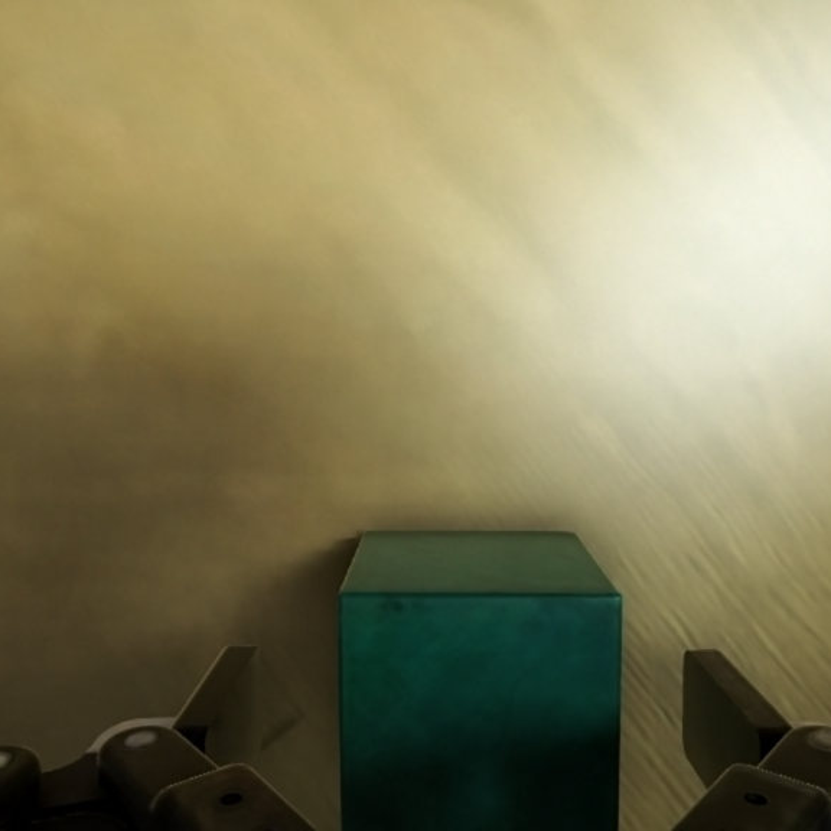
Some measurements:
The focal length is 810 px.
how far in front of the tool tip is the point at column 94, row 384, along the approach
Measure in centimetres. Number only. 2.0
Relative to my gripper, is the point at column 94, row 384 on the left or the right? left
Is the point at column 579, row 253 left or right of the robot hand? right
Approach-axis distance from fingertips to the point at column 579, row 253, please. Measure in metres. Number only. 0.020
